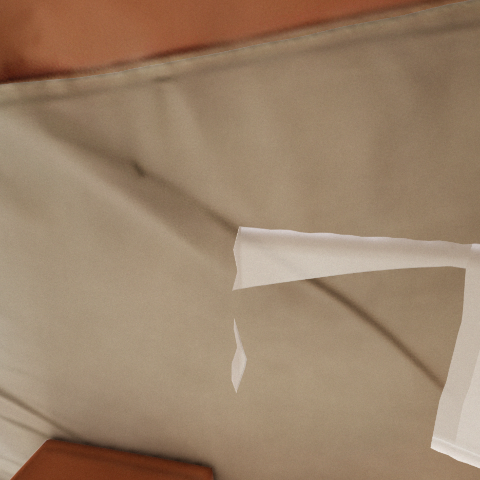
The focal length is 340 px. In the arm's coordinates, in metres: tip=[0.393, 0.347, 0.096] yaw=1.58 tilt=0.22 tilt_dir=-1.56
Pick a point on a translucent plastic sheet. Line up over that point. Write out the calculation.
Translucent plastic sheet: at (477, 368)
Going straight down, the gripper lands at: (265, 338)
Error right in the picture ≈ 0.087 m
Error up in the picture ≈ 0.001 m
Picture right, in the arm's axes = (cos(yaw), sin(yaw)) = (cos(1.58), sin(1.58)) = (-0.009, 1.000)
Picture up, in the arm's axes = (-sin(yaw), cos(yaw)) = (-1.000, -0.009)
Move = error right · picture right + error up · picture up = 0.087 · (-0.009, 1.000) + 0.001 · (-1.000, -0.009) = (-0.002, 0.087) m
New position = tip + move = (0.393, 0.347) + (-0.002, 0.087) = (0.391, 0.434) m
Length of the move = √((-0.002)² + 0.087²) = 0.087 m
Lined up before the move (within 0.02 m)? 0.087 ≥ 0.02, so no
